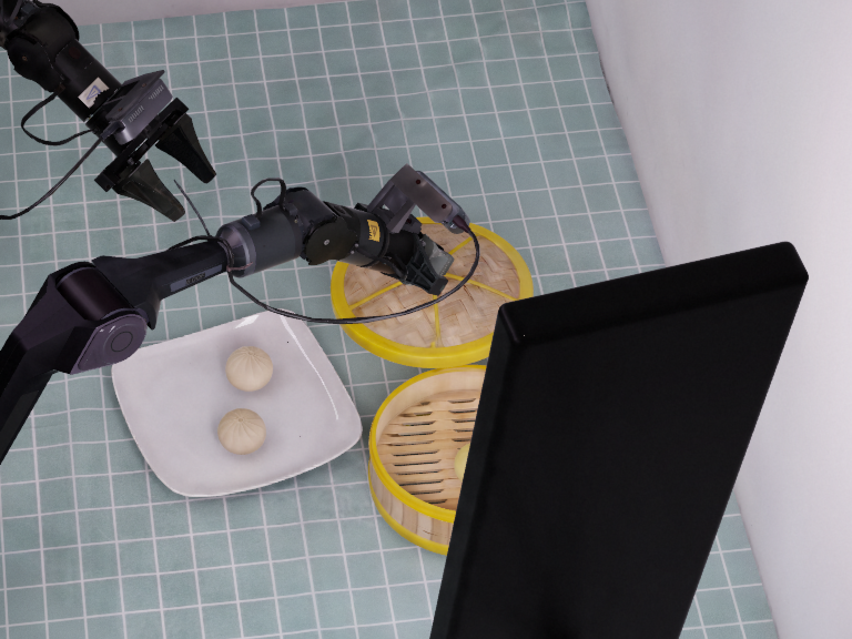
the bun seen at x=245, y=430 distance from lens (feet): 10
